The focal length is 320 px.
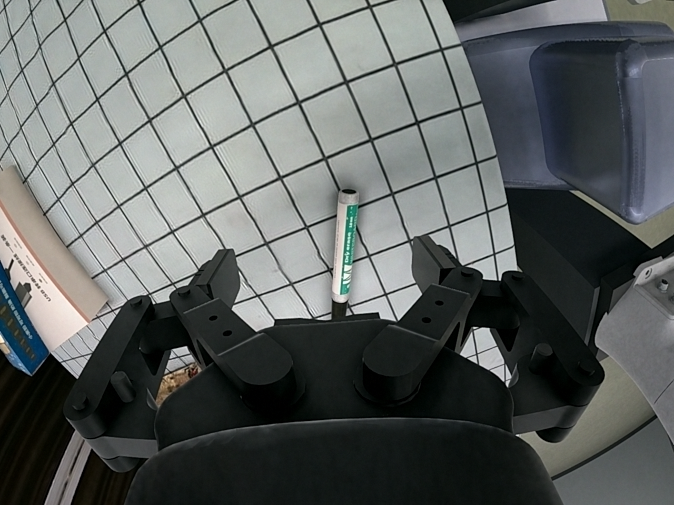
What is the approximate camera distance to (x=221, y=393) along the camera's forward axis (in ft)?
0.207

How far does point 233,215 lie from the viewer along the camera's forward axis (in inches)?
10.19

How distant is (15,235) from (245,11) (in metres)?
0.314

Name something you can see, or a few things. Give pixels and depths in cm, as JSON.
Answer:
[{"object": "marker", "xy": [346, 203], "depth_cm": 23.9}, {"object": "white cardboard box", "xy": [58, 284], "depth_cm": 24.3}]

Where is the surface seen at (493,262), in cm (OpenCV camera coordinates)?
(15.6, 1.0, 28.9)

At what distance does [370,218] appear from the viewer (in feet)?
0.863

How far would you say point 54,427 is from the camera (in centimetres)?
38.4

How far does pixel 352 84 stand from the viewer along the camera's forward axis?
8.14 inches

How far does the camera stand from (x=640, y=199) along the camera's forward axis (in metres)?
0.221

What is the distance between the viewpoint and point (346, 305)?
29.5cm

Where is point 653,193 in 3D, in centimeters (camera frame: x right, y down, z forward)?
(34.5, -6.4, 21.6)

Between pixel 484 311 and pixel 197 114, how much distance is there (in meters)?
0.234

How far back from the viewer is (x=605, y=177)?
0.257 meters

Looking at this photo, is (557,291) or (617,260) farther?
(557,291)

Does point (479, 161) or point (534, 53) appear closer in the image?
point (479, 161)

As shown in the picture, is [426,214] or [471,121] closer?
[471,121]

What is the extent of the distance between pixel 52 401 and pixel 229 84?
0.723 meters

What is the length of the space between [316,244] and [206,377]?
211 millimetres
